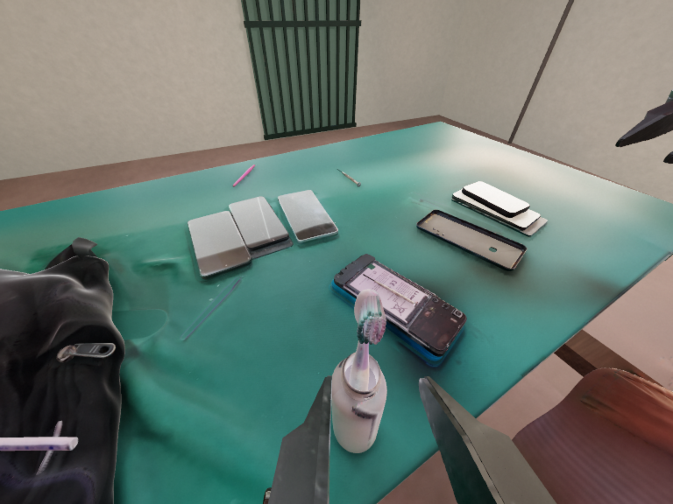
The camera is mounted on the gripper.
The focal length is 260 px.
Measured against the claw, the black back cover at (468,241) lies right.
The approach-axis offset between the TCP and the open black phone at (428,326) is 20 centimetres.
In image space, the end effector points at the pale plastic stick at (32,444) after moving down.
To face the phone at (219,233) head-on, the hand should translate 22 centimetres left and 1 centimetre up.
Distance from the claw tips to point (261,251) is estimated at 37 centimetres.
In this image, the pale plastic stick at (32,444) sits on the gripper's left.
